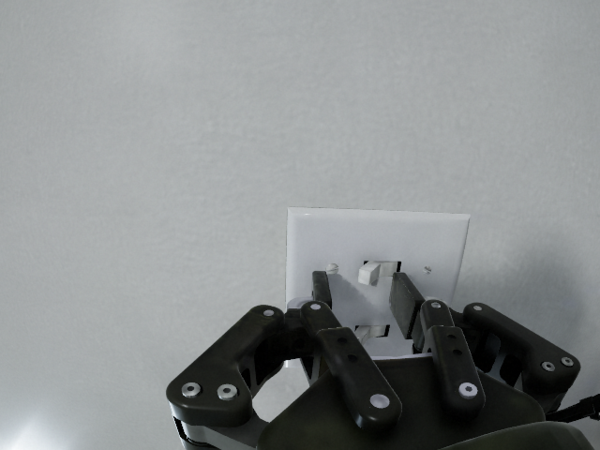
**Question:** Can you tell me the distance from the gripper's fingers to the light switch seen at column 365, row 330? I need it in cm.
**Answer:** The light switch seen at column 365, row 330 is 3.8 cm away.

**Question:** side-to-side offset of the surface at column 382, row 33 from fingertips
I need it in cm.
**Answer:** 1.4 cm right or so.

**Question:** left or right for the surface at column 587, row 347
**Answer:** The answer is right.

